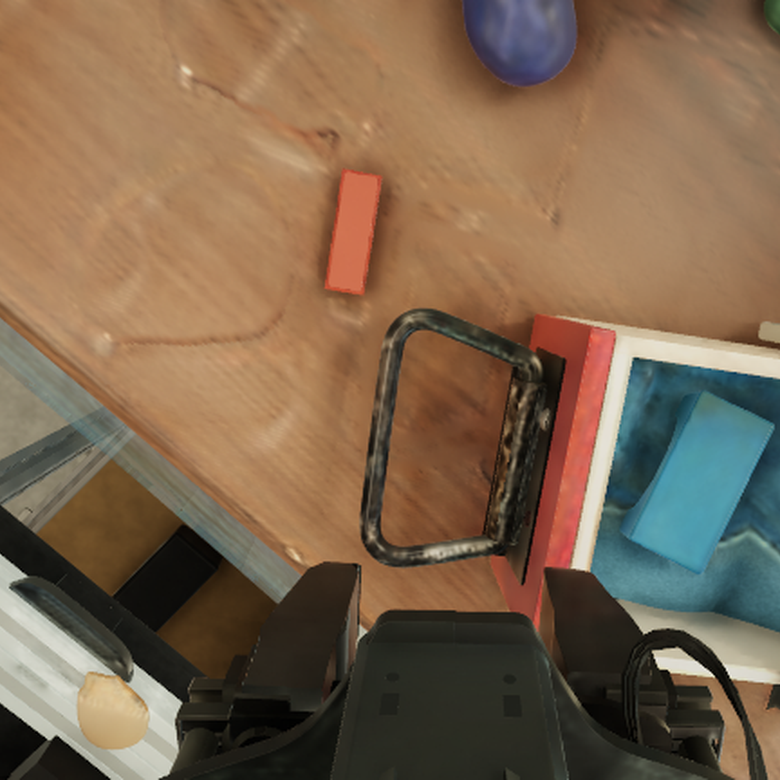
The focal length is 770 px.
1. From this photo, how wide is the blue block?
29 millimeters
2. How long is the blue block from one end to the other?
59 millimeters
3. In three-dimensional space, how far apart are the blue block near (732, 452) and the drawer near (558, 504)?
67 millimeters
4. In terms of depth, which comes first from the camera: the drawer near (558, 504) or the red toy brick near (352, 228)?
The drawer
